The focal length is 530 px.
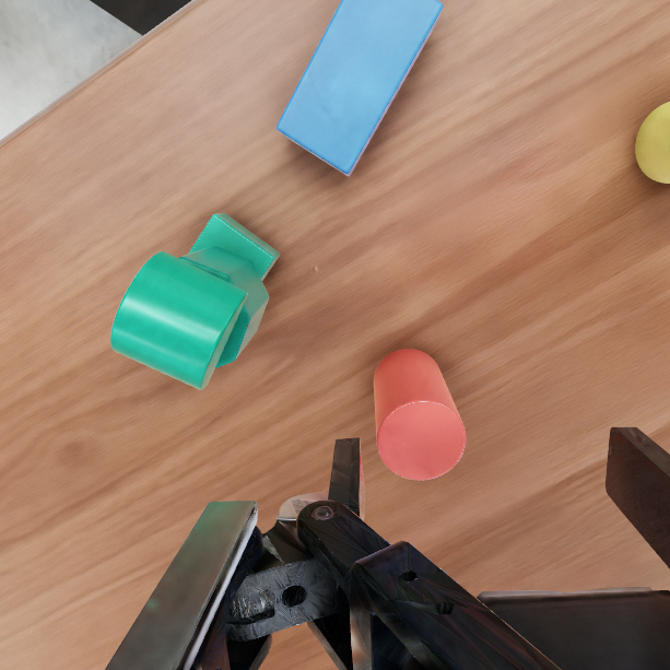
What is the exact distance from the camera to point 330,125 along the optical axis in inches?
7.15

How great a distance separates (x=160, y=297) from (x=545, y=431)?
0.175 metres

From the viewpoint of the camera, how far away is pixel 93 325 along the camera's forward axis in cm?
23.5

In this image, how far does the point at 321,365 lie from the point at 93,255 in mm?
105

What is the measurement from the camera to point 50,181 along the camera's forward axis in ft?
0.724

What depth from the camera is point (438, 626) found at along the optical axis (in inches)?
2.85

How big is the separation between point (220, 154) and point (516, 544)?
222mm

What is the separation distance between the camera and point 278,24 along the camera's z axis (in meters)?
0.201

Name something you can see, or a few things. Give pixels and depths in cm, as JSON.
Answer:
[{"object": "green block", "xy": [246, 245], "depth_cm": 20.7}]

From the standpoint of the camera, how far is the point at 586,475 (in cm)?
24.0

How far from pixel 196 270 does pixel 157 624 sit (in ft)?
0.360

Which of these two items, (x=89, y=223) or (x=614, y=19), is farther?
(x=89, y=223)

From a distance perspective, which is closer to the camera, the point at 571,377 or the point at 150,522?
the point at 571,377

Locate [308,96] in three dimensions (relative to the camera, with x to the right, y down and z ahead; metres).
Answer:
(-0.008, -0.078, 0.180)

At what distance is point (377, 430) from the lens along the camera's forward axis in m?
0.176

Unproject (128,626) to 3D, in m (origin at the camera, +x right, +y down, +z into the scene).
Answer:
(-0.107, 0.153, 0.276)

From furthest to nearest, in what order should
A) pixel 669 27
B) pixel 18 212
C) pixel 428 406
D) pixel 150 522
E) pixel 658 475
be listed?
pixel 150 522 > pixel 18 212 > pixel 669 27 > pixel 428 406 > pixel 658 475

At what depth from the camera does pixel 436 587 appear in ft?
0.262
